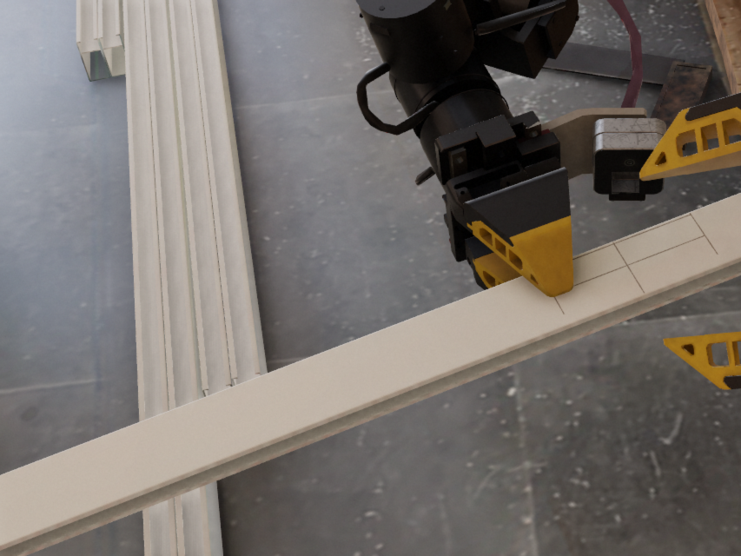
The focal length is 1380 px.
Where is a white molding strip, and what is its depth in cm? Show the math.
Pixel: (73, 483)
Edge pixels: (369, 334), (398, 409)
Apparent size = √((398 − 369)² + (409 − 334)²) = 80 px
Actual size ≈ 4.3 cm
Depth = focal length × actual size ÷ apparent size = 1380 × 4.3 ÷ 80 = 74.2 cm
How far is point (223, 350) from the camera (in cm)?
86.8
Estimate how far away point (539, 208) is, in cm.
74.6
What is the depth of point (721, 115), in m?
0.617
